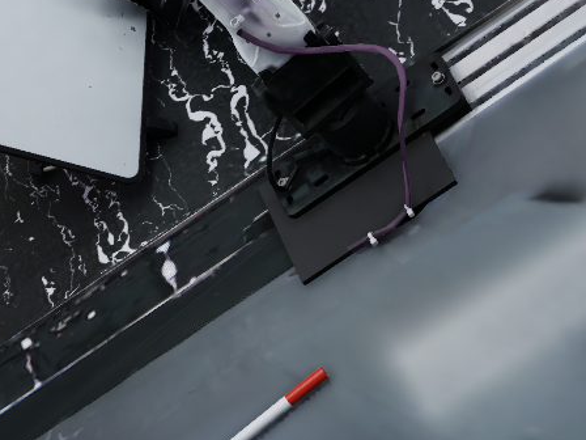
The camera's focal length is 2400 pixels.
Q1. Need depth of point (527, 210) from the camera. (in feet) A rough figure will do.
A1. 7 feet

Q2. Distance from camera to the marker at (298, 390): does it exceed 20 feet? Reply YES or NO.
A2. NO

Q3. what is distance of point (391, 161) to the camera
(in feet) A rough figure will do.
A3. 7 feet

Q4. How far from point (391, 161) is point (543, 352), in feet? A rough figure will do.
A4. 1 foot

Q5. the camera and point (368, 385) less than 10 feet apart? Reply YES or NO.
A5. YES

